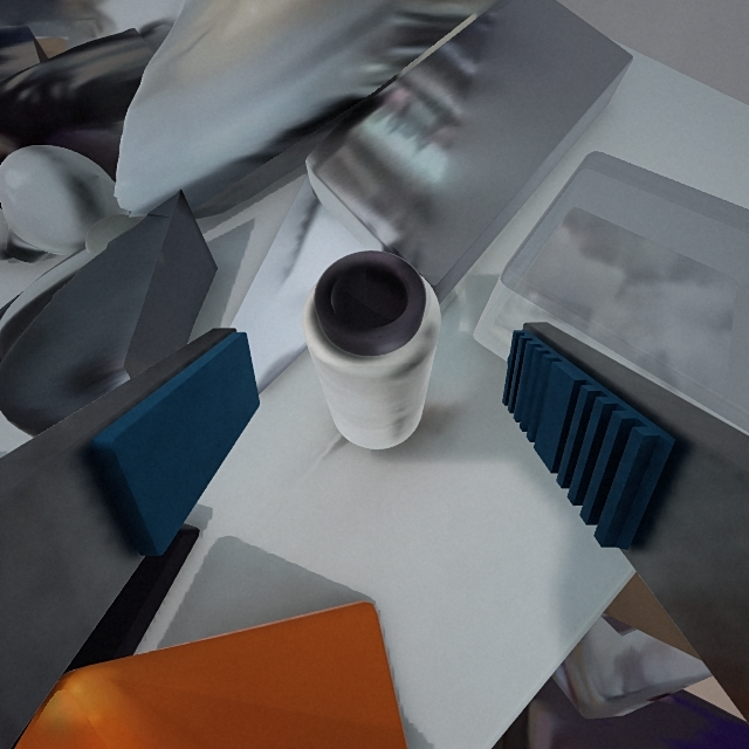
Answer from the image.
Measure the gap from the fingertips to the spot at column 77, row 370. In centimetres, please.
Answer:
15.2 cm
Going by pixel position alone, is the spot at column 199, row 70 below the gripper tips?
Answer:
no
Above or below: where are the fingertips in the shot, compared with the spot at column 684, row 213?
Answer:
below
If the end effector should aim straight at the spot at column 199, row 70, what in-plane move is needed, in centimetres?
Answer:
11.7 cm to the left; 12.4 cm up
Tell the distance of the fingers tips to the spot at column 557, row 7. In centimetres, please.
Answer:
41.8 cm
